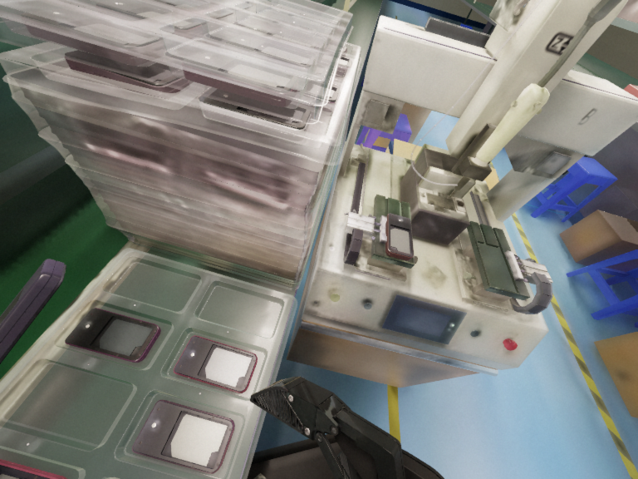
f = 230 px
[INFO] the stacked tray at (43, 116) distance to camera (cm): 25
[INFO] depth of the machine at (508, 273) (cm): 50
[INFO] estimated depth of the surface at (611, 104) (cm): 44
[INFO] line length the stacked tray at (43, 116) to the machine at (508, 273) (cm): 77
